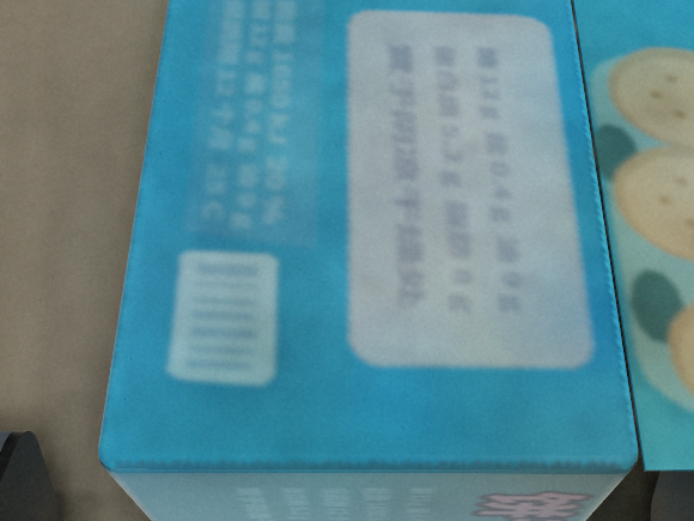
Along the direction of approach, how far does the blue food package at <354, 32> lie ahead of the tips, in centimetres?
3.3 centimetres

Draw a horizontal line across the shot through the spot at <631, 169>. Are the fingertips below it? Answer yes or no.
yes

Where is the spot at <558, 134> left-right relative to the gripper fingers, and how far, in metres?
right 0.027 metres

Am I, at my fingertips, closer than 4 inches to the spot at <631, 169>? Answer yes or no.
yes

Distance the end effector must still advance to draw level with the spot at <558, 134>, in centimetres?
1.8 centimetres

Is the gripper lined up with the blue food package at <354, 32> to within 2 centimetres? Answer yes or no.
no

